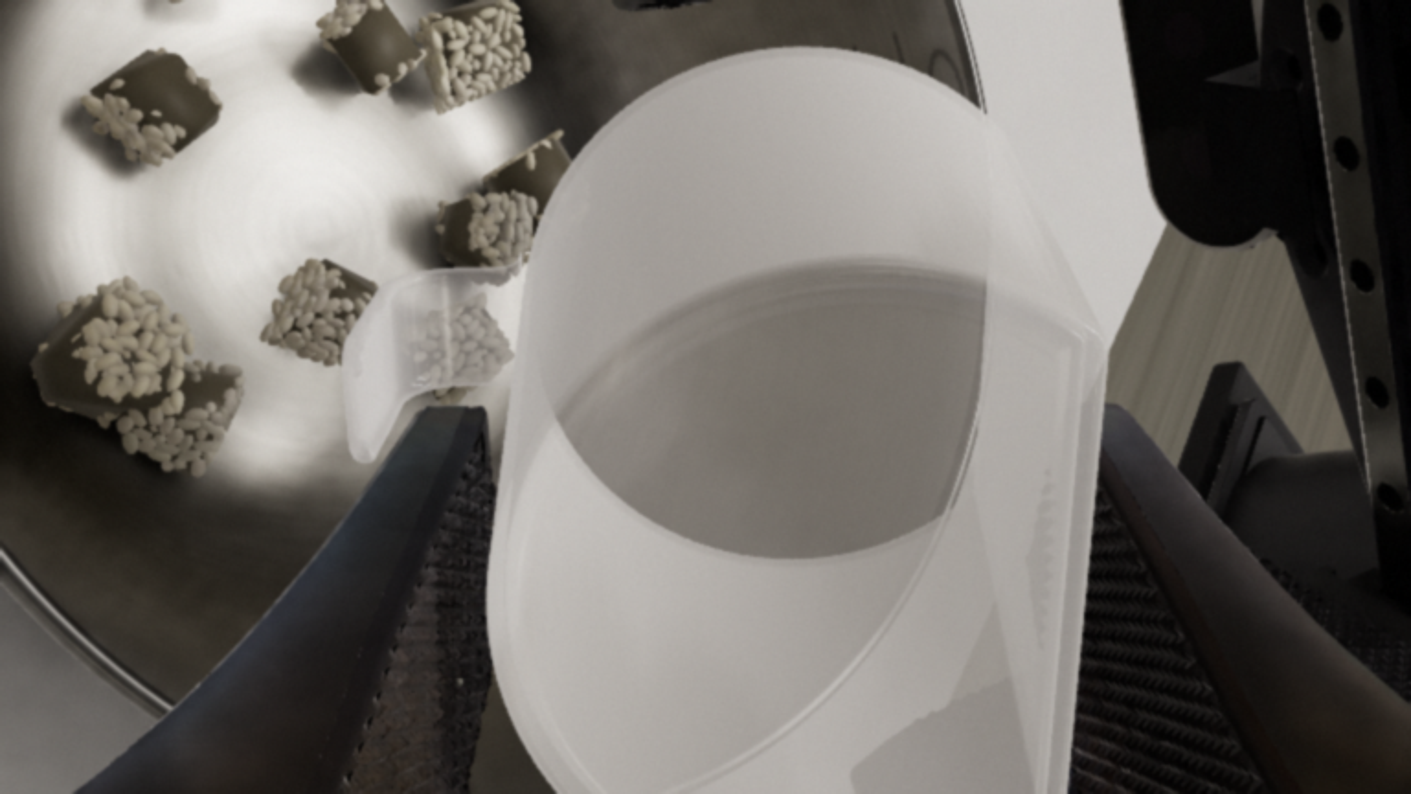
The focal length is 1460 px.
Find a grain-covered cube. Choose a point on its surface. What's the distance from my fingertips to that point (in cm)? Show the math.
Where the fingertips would meet: pixel (767, 465), depth ≈ 14.2 cm
Grain-covered cube: pixel (366, 22), depth ≈ 29.3 cm
Forward = object depth − fingertip depth = 29.3 − 14.2 = 15.1 cm
Right of the fingertips ≈ -7.4 cm
Down from the fingertips ≈ -8.1 cm
Straight-line distance = √(forward² + right² + down²) = √(15.1² + (-7.4)² + (-8.1)²) = 18.7 cm
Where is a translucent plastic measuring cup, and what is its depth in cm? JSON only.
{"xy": [790, 590], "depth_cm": 11.6}
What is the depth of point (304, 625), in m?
0.106
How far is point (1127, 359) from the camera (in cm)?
182.5
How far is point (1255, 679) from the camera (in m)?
0.099
